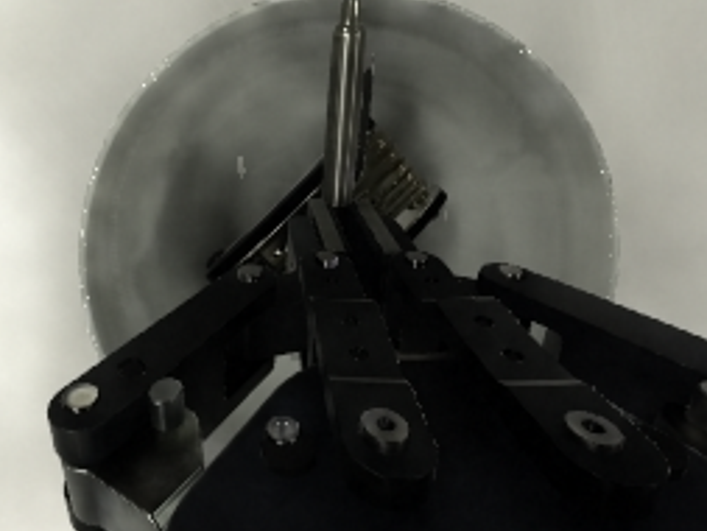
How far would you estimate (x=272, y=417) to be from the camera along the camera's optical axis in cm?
8.5

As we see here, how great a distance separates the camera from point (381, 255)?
13.7 centimetres

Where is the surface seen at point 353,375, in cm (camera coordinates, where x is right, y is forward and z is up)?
(-0.2, 8.5, -1.6)

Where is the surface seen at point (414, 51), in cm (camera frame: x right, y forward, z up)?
(1.7, 17.1, 6.9)

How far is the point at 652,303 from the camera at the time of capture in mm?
272

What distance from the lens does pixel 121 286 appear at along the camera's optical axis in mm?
156

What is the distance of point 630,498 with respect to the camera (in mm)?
75

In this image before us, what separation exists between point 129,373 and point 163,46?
16.8cm

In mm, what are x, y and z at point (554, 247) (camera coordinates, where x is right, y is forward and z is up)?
(57, 186, 8)

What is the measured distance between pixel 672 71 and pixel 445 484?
9.42 inches

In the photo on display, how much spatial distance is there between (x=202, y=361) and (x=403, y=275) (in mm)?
50

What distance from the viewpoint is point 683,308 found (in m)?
0.28

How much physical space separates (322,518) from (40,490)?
0.22m

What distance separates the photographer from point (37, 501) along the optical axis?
0.22 meters

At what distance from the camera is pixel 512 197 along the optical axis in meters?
0.20

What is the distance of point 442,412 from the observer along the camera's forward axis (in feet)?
0.30
